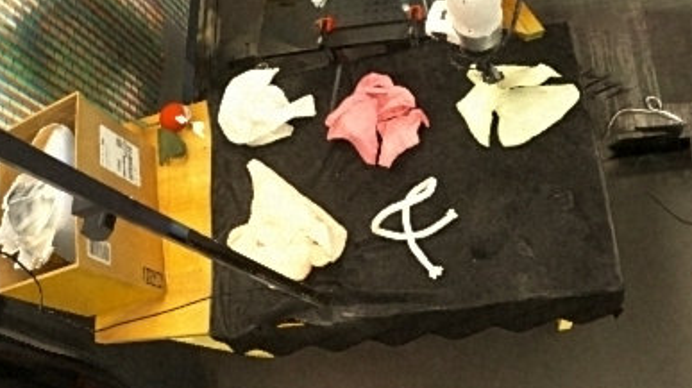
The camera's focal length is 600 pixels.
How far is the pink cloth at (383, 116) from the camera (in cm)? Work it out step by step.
True size ≈ 16.5 cm
Opposite edges: (356, 148), (407, 91)
Size in pixels = √((407 − 356)² + (148 − 91)²) = 76 px
Depth = focal length × true size / size in pixels = 600 × 16.5 / 76 = 130.3 cm
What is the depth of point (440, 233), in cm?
119.6
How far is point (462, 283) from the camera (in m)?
1.160
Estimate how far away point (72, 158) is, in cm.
119.9
